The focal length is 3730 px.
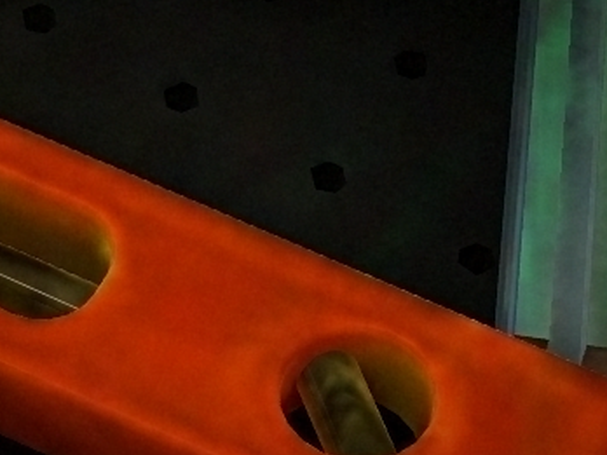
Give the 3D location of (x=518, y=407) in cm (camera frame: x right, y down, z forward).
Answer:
(2.9, 2.4, 50.1)

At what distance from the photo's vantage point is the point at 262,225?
0.545 metres

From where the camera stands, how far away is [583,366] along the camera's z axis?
50.7 cm

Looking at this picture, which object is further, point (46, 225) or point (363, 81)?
point (363, 81)

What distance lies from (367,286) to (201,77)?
0.202 feet

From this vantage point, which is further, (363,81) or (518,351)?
(363,81)

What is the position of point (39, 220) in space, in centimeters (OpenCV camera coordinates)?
(-3.7, -0.1, 52.3)

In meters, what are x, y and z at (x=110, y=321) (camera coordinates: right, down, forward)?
(-0.026, 0.013, 0.504)

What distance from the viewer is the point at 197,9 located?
0.566m

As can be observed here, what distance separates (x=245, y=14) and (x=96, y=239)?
0.062 m

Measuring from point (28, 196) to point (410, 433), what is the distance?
0.209 ft

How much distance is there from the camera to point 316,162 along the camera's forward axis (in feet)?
1.813

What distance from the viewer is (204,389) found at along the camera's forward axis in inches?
19.64

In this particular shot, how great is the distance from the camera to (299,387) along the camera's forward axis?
20.14 inches

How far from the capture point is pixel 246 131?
55.4 centimetres

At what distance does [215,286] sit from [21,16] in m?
0.073

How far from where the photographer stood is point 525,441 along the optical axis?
49.8cm

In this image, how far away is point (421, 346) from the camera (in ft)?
1.661

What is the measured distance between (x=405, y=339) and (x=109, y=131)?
0.068 metres

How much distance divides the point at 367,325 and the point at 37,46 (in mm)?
81
